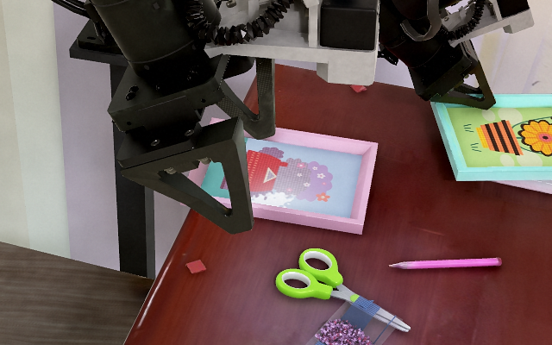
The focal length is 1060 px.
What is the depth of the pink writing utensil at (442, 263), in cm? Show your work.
Actual size ≈ 10.9 cm
Opposite edges: (388, 266), (501, 261)
Size in the image = √((501 - 388)² + (266 - 261)²) = 113 px
Distance = focal length · actual size / size in the image = 1060 · 10.9 / 113 = 102.2 cm
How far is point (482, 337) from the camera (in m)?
0.939
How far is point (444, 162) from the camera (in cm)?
113.8
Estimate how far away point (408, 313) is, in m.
0.957
